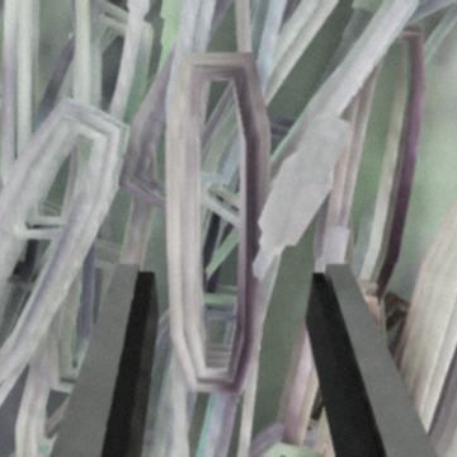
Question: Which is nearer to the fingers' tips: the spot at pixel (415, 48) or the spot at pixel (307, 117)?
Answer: The spot at pixel (307, 117)

